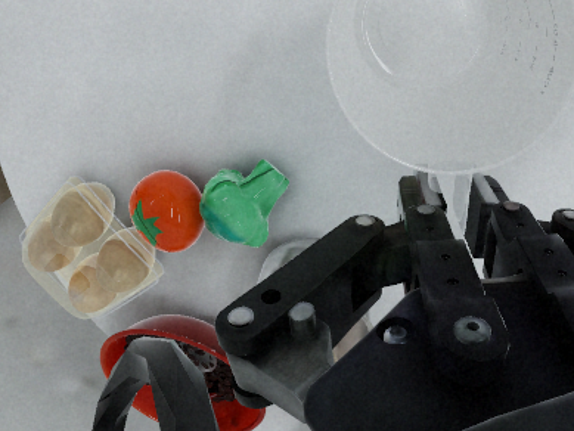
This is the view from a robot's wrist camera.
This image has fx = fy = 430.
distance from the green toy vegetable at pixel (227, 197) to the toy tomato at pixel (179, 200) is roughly 3.7 centimetres
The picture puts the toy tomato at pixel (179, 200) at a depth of 28.6 centimetres.
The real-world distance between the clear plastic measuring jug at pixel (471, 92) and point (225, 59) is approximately 16.4 centimetres.
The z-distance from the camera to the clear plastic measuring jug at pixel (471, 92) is 17.6 centimetres.
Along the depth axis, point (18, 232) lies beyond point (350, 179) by 43.5 centimetres.
